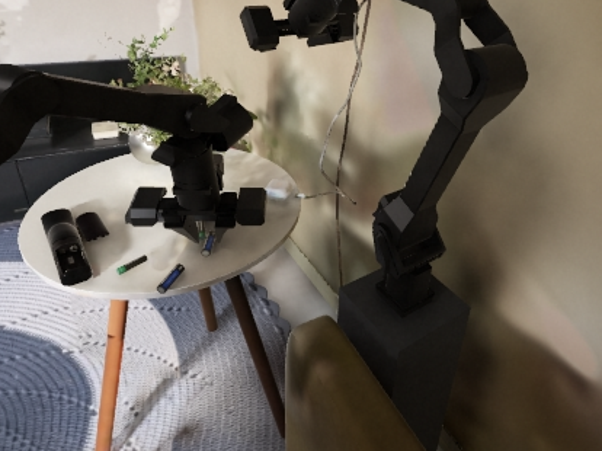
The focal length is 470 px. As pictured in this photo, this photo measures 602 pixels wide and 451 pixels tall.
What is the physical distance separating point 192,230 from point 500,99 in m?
0.506

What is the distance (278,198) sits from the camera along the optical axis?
90.1 cm

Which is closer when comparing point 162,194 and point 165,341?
point 162,194

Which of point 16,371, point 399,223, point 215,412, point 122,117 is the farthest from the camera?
point 16,371

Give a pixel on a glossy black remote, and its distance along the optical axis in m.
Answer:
(69, 272), 0.730 m

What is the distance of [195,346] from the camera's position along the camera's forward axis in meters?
1.381

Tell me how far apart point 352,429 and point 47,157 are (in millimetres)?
1523

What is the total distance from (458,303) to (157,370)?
898mm

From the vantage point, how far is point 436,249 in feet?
2.094

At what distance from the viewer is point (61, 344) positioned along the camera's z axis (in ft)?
4.621

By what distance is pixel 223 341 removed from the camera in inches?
54.79

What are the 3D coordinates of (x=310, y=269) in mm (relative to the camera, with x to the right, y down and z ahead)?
(46, 134, 1551)

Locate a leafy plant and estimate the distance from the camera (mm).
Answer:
(133, 51), 861 mm

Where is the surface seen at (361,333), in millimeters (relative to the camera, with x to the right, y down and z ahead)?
(95, 154, 704)

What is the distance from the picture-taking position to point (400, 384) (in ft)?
2.217

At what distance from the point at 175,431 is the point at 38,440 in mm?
278

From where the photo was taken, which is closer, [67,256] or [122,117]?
[122,117]

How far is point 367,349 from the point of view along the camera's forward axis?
2.307ft

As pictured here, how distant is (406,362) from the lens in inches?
25.69
